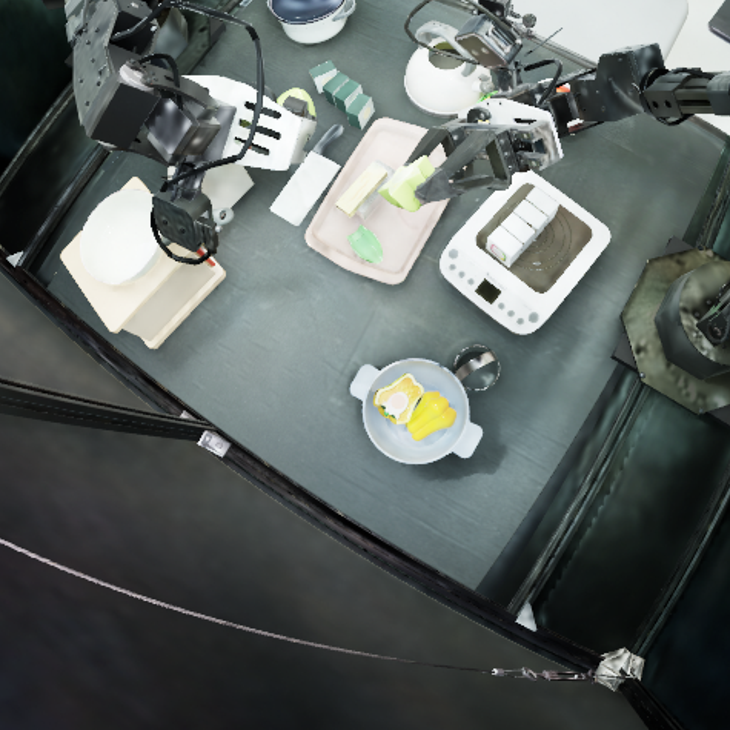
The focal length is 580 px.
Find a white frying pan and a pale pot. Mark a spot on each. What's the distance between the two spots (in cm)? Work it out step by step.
White frying pan: pixel (112, 225), depth ≈ 64.8 cm
Pale pot: pixel (447, 441), depth ≈ 65.8 cm
Difference across the image ≈ 49.3 cm
Depth difference = 65.8 - 64.8 = 1.0 cm
Straight-line distance = sqrt(difference across the image^2 + depth difference^2) = sqrt(49.3^2 + 1.0^2) = 49.3 cm
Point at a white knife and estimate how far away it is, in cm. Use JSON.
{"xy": [300, 203], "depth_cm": 76.4}
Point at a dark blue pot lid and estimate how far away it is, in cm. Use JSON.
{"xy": [311, 2], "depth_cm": 77.7}
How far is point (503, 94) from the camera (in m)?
0.49
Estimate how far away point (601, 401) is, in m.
0.68
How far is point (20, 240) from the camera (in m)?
0.78
